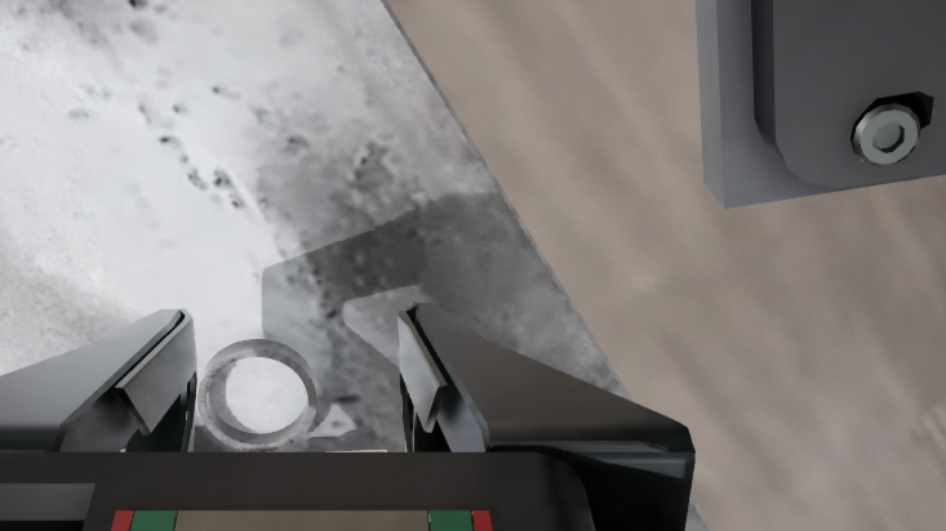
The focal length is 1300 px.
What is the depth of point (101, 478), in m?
0.120
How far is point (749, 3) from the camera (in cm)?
18.8
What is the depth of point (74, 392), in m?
0.142
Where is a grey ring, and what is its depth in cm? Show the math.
Location: (229, 357)
Edge pixels: (197, 395), (317, 395)
Size in the image = 317 - 197 = 120 px
Real size ≈ 2.1 cm
Depth = focal length × real size / size in the image = 1300 × 2.1 / 120 = 22.8 cm
